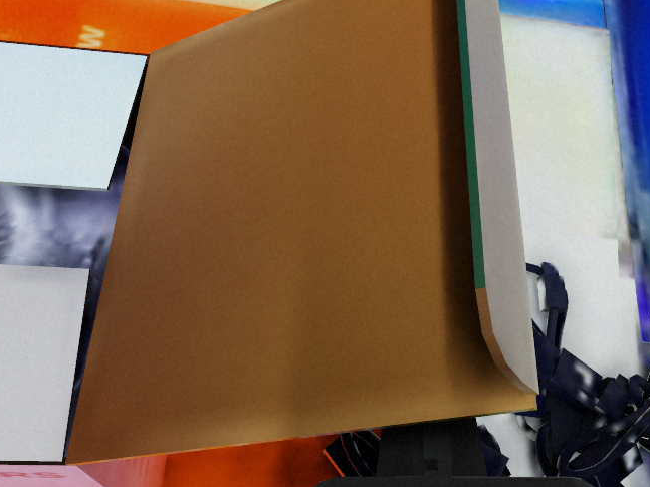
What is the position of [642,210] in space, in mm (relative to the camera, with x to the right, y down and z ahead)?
(143, -15, 317)

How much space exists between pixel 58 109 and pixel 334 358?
0.317 ft

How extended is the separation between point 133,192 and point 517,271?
0.093 metres

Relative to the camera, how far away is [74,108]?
17.4cm

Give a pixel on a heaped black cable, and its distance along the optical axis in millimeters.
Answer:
(603, 468), 233 millimeters

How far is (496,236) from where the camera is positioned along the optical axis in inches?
3.82

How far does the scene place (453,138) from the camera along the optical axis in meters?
0.122

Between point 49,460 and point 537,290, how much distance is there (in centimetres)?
20.7

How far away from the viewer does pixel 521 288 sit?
10.2 cm

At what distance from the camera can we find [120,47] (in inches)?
13.01

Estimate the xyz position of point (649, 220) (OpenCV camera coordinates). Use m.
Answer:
(0.145, -0.010, 0.315)

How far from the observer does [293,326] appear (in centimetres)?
12.5

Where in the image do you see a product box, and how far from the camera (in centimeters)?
(380, 196), 12.6 centimeters

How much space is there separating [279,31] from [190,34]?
0.192 meters

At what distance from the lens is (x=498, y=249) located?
0.097 meters

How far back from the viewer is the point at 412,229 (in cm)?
11.9
